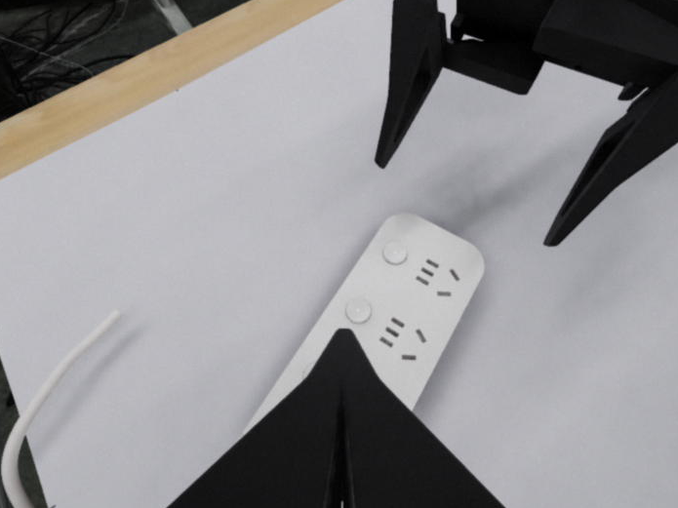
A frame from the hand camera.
> Which of these two is further from the camera: the point at (624, 35), the point at (239, 112)?
Options: the point at (239, 112) | the point at (624, 35)
the point at (239, 112)
> Which of these two is further from the camera: the point at (167, 324), the point at (343, 62)?
Options: the point at (167, 324) | the point at (343, 62)
the point at (343, 62)
> Which of these two is further from the camera: the point at (72, 330), the point at (2, 135)?
Options: the point at (72, 330) | the point at (2, 135)
the point at (2, 135)
> Estimate how far from the lens the point at (205, 266) is.
Options: 14.6 cm | 25.9 cm
25.9 cm
> Let me check the distance from the point at (72, 330) to the point at (239, 112).
Options: 14.5 cm | 20.9 cm
20.9 cm
> Give an estimate of the distance between the point at (167, 324) and the point at (343, 62).
Options: 15.5 cm | 8.9 cm | 5.1 cm | 26.9 cm
26.9 cm
